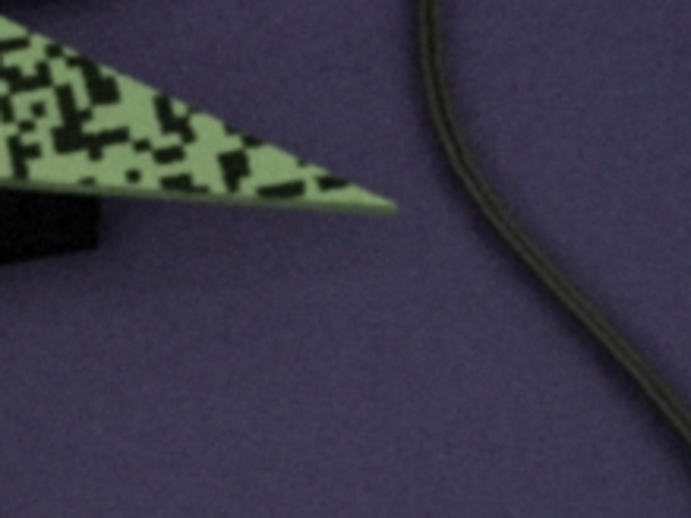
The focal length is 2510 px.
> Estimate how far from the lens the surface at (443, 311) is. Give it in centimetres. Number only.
95.6
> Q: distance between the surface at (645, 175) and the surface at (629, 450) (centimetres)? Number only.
11.6
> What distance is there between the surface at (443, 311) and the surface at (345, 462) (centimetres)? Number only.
7.3
